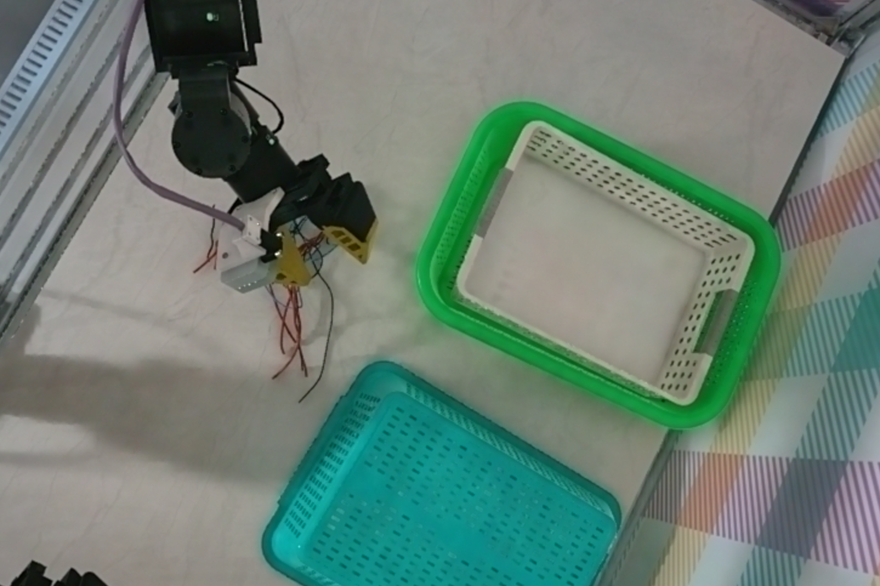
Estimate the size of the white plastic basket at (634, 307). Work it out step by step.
True size ≈ 30.2 cm
Edge pixels: (484, 204), (726, 325)
Size in the image = √((726 − 484)² + (325 − 204)²) = 271 px
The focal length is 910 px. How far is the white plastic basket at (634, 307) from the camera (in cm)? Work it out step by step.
Distance = focal length × true size ÷ size in the image = 910 × 30.2 ÷ 271 = 101.4 cm
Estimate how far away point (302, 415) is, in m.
1.016
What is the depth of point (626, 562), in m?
1.057
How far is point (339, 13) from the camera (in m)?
1.063
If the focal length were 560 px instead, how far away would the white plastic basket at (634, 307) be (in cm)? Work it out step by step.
Distance = focal length × true size ÷ size in the image = 560 × 30.2 ÷ 271 = 62.4 cm
